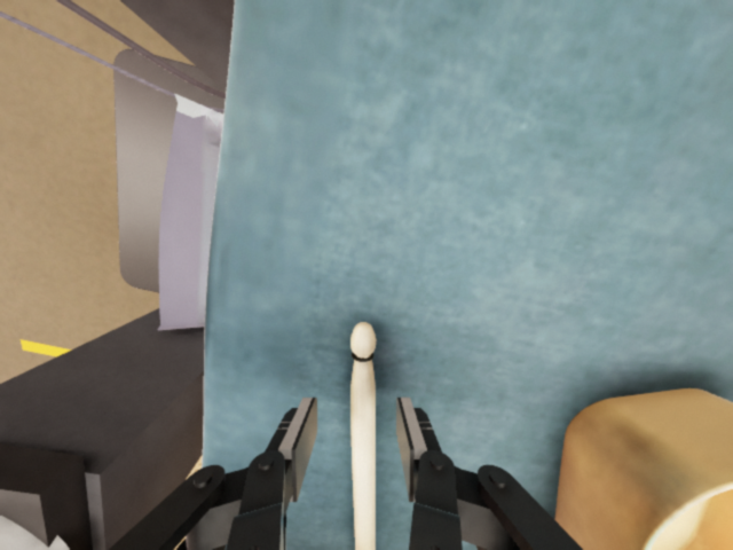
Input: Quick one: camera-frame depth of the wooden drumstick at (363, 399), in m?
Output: I'd estimate 0.133 m.
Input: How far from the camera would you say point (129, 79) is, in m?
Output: It's roughly 0.572 m from the lens.
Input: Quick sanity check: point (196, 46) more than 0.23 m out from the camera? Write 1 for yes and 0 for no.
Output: 1
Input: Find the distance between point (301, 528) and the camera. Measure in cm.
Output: That's 18.1 cm.
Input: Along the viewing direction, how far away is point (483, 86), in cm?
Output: It's 10.7 cm away.
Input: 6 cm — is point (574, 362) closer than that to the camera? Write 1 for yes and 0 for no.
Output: 0
